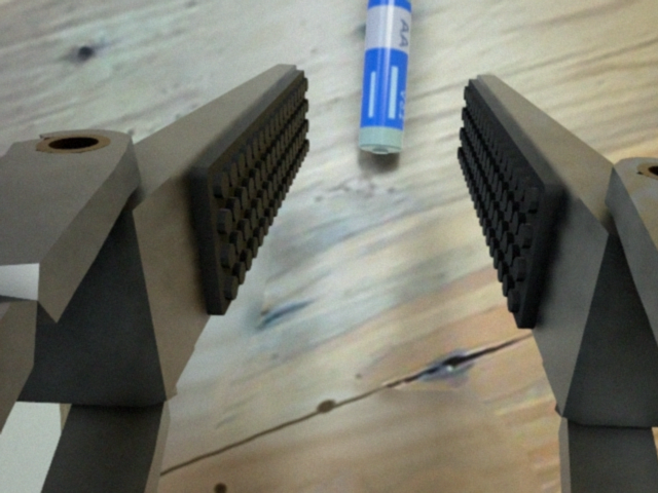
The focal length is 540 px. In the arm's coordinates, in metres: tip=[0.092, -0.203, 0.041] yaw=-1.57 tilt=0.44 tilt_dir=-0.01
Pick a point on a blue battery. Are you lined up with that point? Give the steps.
Blue battery: at (392, 30)
Spot straight below the gripper: (384, 141)
Gap right in the picture: about 0.001 m
Gap up in the picture: about 0.033 m
Picture right, in the arm's axes = (cos(yaw), sin(yaw)) = (cos(-1.57), sin(-1.57)) = (0.001, -1.000)
Picture up, in the arm's axes = (-sin(yaw), cos(yaw)) = (1.000, 0.001)
Move = gap right * picture right + gap up * picture up = 0.001 * (0.001, -1.000) + 0.033 * (1.000, 0.001) = (0.033, -0.001) m
Goal = tip + move = (0.092, -0.203) + (0.033, -0.001) = (0.125, -0.204) m
Distance to move = sqrt(0.033^2 + (-0.001)^2) = 0.033 m
Lined up (within 0.02 m)? 0.033 >= 0.02, so no
